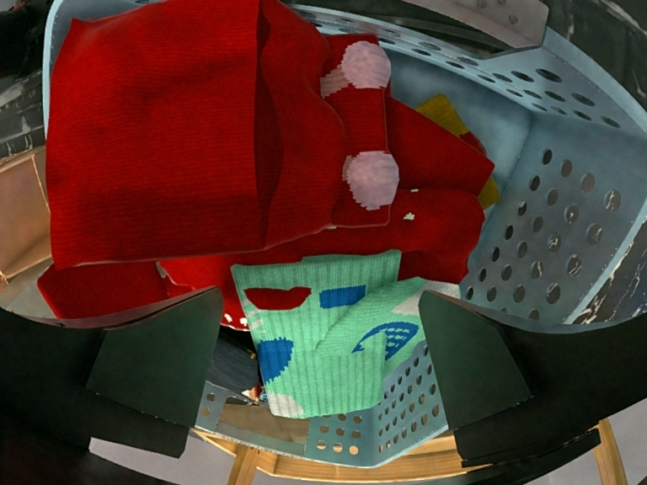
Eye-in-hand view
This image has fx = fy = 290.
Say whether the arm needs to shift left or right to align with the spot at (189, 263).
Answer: Left
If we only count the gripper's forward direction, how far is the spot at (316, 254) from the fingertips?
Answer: Roughly 0.012m
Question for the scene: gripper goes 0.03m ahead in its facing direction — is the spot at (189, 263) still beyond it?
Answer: Nope
